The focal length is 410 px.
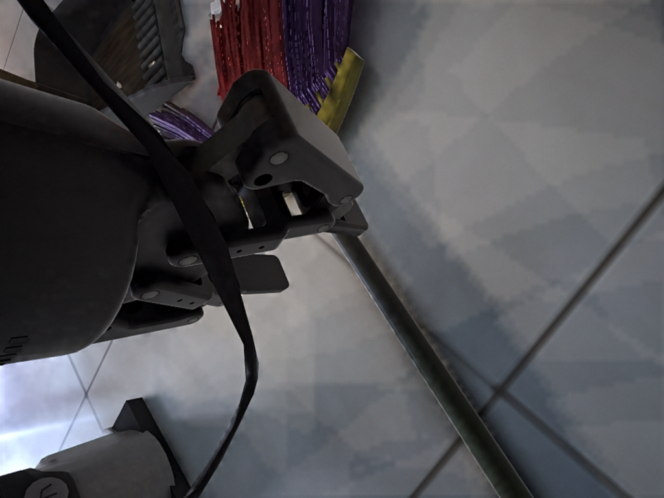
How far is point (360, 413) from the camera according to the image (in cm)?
33.6

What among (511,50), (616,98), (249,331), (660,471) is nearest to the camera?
(249,331)

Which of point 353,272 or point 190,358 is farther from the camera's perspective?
point 190,358

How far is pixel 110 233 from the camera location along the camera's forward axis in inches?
3.93

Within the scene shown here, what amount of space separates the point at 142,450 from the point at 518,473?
0.376 metres

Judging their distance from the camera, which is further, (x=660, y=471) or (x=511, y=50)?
(x=511, y=50)

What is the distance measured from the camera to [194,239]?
4.68 inches

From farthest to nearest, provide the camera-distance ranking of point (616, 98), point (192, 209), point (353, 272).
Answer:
point (353, 272)
point (616, 98)
point (192, 209)

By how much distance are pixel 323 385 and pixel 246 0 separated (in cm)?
38.1

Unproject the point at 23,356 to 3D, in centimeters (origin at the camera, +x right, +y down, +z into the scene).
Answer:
(-7.7, 2.7, 10.3)

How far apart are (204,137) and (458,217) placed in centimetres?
29.9

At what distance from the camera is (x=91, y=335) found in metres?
0.110

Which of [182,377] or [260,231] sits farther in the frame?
[182,377]

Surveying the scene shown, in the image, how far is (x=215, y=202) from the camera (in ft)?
0.416

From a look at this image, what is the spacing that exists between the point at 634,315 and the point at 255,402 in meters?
0.318

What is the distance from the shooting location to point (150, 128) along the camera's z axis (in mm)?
108

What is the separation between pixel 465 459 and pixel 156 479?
0.323m

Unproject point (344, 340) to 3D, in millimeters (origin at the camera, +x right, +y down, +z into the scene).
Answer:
(11, 77, 351)

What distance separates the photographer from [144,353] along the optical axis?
1.696 feet

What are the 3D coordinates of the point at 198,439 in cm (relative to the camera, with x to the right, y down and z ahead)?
(-14.3, 20.4, 44.3)

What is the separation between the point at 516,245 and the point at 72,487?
1.441 feet

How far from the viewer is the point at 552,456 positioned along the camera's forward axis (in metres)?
0.256

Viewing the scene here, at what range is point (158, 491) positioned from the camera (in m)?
0.424
